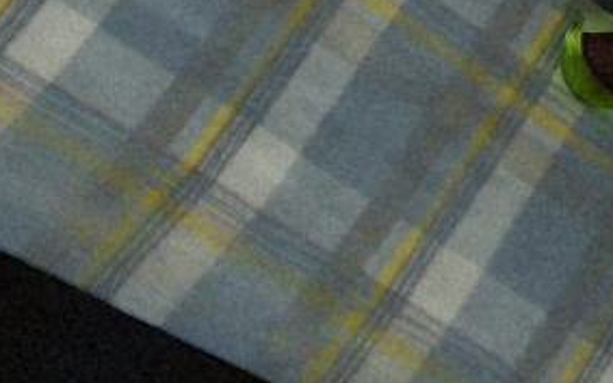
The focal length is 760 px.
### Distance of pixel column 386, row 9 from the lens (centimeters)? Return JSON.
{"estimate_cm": 30.8}

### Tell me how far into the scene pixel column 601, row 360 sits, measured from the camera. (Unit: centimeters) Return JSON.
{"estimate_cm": 31.2}

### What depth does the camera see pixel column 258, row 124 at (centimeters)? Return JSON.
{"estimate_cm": 30.7}

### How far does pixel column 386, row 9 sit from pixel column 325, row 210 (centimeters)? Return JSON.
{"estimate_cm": 8.5}

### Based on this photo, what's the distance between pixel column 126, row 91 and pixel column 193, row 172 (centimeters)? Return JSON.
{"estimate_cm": 3.9}

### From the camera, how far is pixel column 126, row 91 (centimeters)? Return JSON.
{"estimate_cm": 30.6}

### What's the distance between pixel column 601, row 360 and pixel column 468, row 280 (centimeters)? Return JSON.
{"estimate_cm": 6.8}

